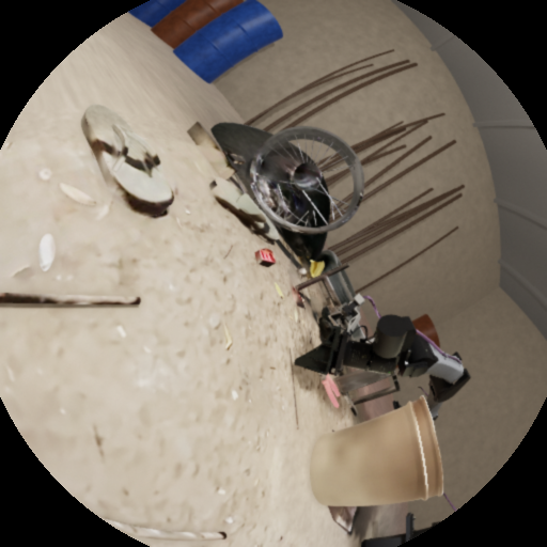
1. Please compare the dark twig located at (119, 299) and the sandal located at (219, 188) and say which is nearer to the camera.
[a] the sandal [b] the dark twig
[b] the dark twig
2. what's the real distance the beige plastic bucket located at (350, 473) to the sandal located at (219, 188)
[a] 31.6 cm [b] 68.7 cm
[b] 68.7 cm
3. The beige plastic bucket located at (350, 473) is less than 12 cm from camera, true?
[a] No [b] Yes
[a] No
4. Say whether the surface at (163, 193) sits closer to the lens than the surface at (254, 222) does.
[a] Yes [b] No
[a] Yes
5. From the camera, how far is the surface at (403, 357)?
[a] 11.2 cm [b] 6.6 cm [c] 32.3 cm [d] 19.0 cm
[c] 32.3 cm
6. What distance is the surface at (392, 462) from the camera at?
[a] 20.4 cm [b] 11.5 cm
[a] 20.4 cm
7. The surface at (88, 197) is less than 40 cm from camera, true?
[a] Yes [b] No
[a] Yes
